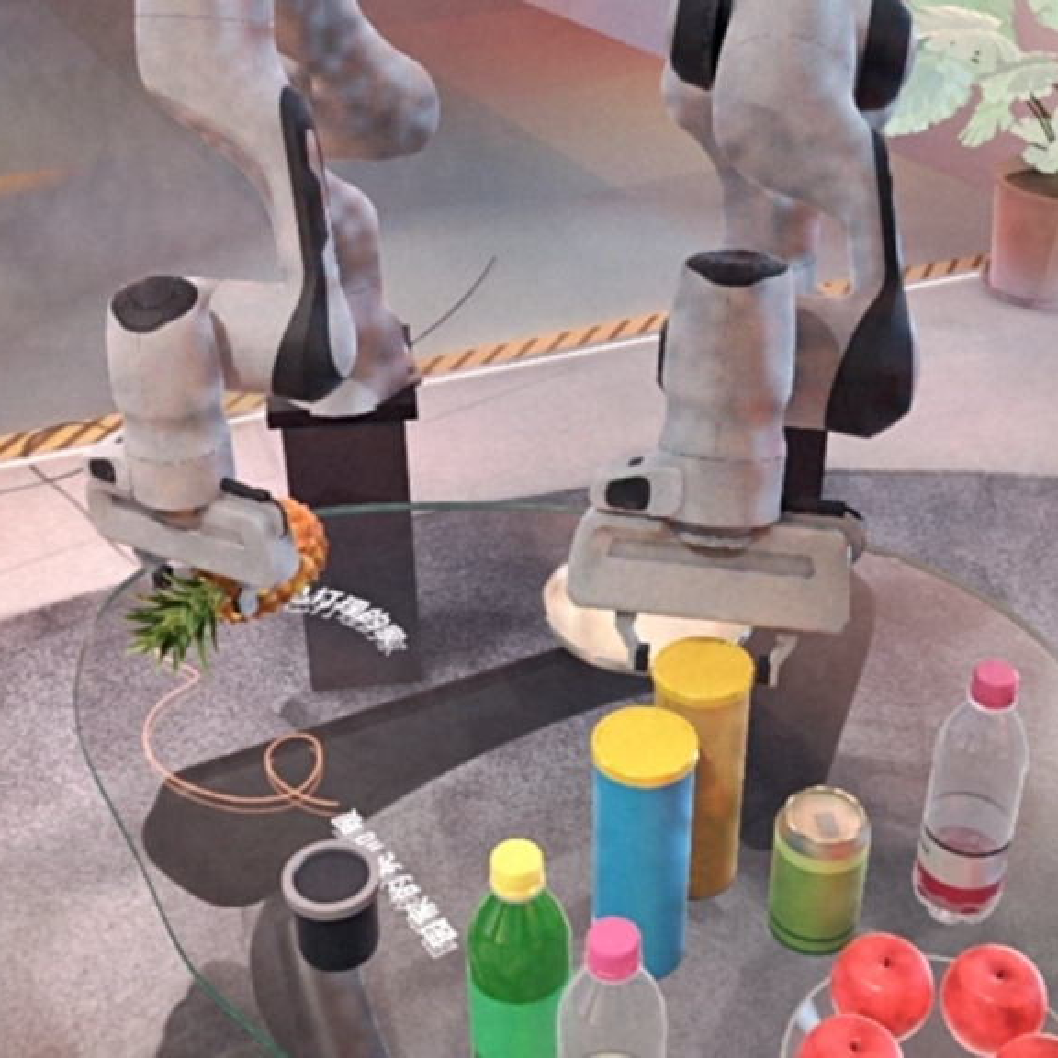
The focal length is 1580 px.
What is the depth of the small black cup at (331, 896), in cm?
111.3
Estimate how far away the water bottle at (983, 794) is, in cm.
107.6
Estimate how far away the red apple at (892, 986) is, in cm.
103.3
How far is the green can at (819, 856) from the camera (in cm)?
115.7
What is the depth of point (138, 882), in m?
1.714
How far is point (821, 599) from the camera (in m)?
1.086
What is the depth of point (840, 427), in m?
1.127
